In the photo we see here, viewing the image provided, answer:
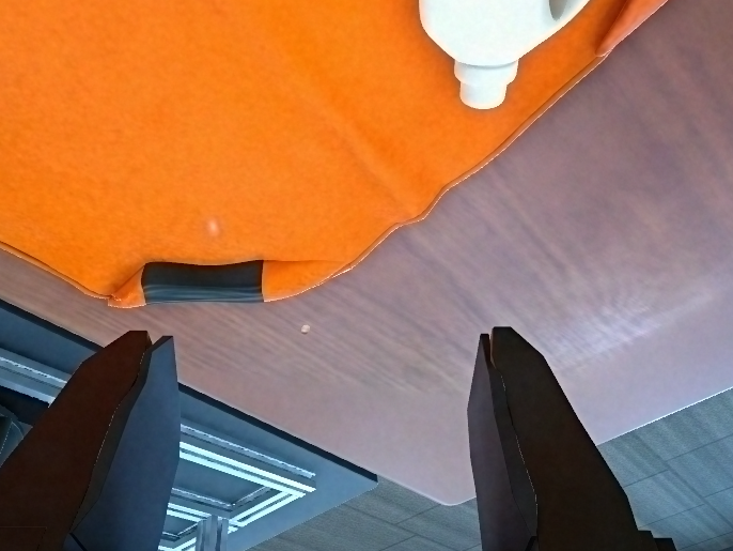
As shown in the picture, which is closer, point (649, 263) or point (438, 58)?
point (438, 58)

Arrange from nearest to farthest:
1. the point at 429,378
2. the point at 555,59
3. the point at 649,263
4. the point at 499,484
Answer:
the point at 499,484 < the point at 555,59 < the point at 649,263 < the point at 429,378

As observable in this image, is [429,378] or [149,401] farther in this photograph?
[429,378]

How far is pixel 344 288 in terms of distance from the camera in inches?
10.16

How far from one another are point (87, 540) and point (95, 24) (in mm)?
147

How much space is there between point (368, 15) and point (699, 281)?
0.21 m

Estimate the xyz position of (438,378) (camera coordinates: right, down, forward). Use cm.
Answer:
(4.0, 5.7, 31.5)

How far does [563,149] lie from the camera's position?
0.22m

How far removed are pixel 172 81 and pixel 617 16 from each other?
143mm

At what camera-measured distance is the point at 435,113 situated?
0.644 feet

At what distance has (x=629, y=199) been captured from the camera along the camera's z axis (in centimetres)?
23.9

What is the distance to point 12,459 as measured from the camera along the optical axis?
0.259 ft

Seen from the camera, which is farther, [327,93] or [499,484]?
[327,93]

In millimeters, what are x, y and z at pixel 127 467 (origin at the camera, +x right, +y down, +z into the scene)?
(-35, 28, 83)

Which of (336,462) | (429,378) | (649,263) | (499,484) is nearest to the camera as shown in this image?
(499,484)

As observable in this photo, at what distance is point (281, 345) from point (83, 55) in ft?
0.51

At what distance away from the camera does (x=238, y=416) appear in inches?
16.87

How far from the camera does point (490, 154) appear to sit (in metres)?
0.21

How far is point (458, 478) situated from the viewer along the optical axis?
15.91 inches

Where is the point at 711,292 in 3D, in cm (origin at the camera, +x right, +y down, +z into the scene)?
(17.6, 0.9, 28.7)

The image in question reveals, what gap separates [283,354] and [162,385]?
189 millimetres

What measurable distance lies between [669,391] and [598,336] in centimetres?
8.7

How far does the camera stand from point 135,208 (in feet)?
0.69
